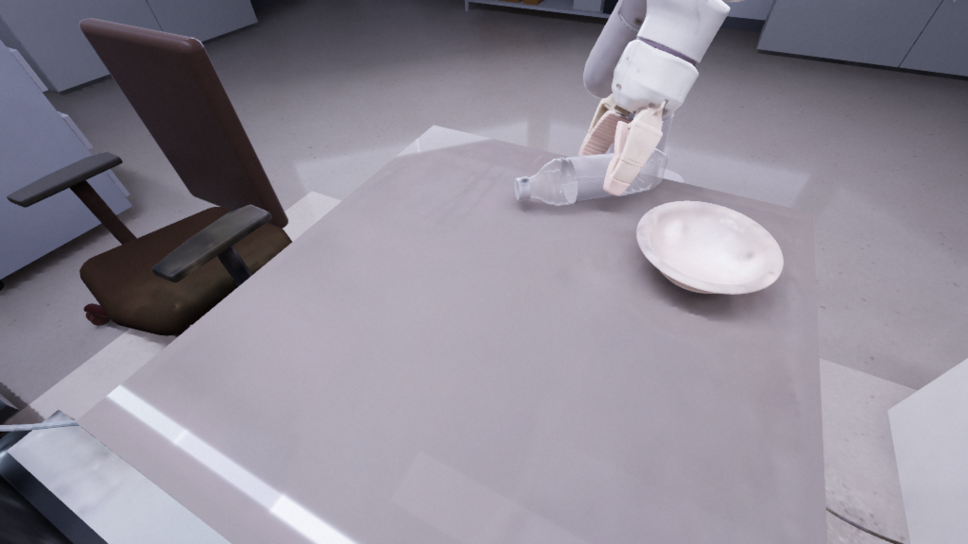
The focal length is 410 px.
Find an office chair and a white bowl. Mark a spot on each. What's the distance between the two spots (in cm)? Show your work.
Office chair: at (197, 127), depth ≈ 107.7 cm
White bowl: at (674, 246), depth ≈ 51.4 cm
Gap across the image ≈ 104.1 cm
Depth gap = 107.7 − 51.4 = 56.3 cm
Straight-line distance = √(gap across the image² + depth gap²) = √(104.1² + 56.3²) = 118.3 cm
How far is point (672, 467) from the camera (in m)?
0.34
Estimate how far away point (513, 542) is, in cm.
30.7
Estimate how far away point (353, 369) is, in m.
0.41
